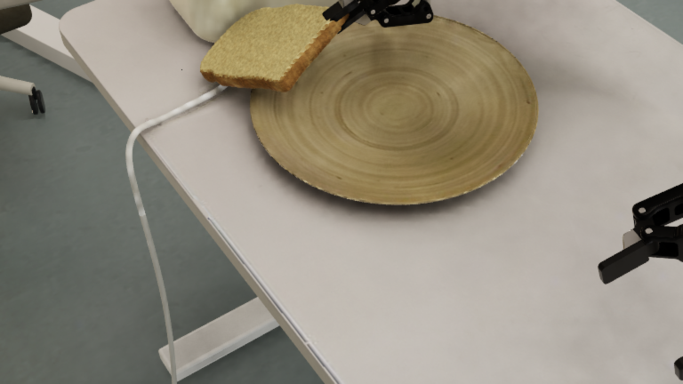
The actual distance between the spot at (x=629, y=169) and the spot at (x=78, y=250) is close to 120 cm.
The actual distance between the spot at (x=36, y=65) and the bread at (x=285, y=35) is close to 142 cm.
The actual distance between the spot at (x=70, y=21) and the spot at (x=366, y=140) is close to 41 cm.
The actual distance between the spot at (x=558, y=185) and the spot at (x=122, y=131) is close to 133 cm.
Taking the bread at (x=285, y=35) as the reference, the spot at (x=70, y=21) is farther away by 15 cm.
